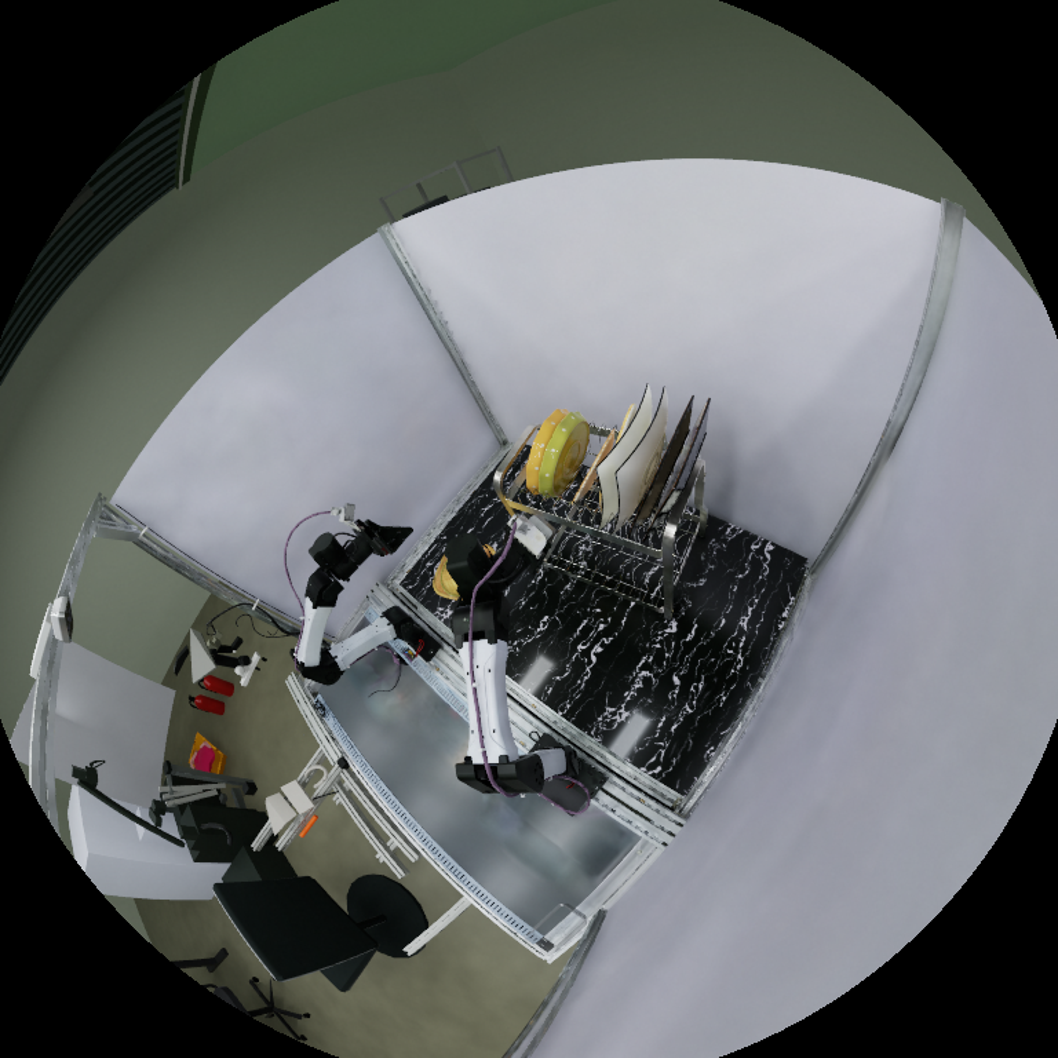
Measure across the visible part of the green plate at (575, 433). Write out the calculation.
Real size: about 18.4 cm
Opposite edges: (550, 495), (578, 411)
Apparent size = sqrt((578 - 550)^2 + (495 - 411)^2) = 89 px
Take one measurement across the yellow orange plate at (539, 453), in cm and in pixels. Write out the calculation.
Real size: about 17.5 cm
Opposite edges: (529, 490), (557, 409)
Apparent size = sqrt((557 - 529)^2 + (490 - 409)^2) = 86 px
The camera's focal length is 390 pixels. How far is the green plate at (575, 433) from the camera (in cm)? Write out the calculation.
Distance = focal length * real size / apparent size = 390 * 18.4 / 89 = 80.6 cm
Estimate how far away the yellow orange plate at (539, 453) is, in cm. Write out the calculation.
Distance = focal length * real size / apparent size = 390 * 17.5 / 86 = 79.4 cm
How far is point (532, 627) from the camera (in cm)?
106.2
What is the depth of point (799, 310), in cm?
44.0
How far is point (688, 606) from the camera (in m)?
0.944
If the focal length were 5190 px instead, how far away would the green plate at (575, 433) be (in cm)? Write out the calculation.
Distance = focal length * real size / apparent size = 5190 * 18.4 / 89 = 1073.0 cm
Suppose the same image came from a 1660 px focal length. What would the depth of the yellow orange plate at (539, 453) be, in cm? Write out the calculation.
Distance = focal length * real size / apparent size = 1660 * 17.5 / 86 = 337.8 cm
